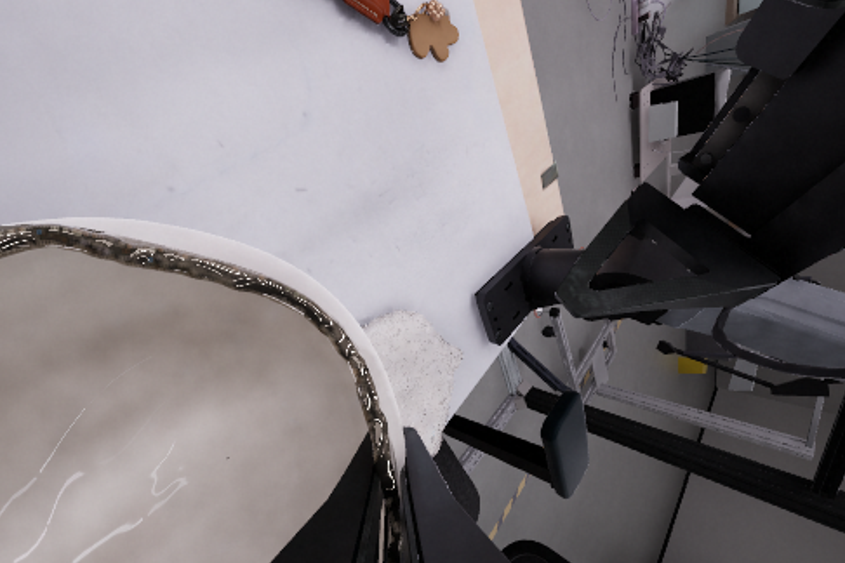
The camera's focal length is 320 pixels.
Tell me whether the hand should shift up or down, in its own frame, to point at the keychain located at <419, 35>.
up
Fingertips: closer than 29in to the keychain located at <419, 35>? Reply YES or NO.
YES
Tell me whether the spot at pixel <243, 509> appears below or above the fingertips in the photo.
below
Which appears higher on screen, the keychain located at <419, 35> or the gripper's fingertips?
the keychain located at <419, 35>
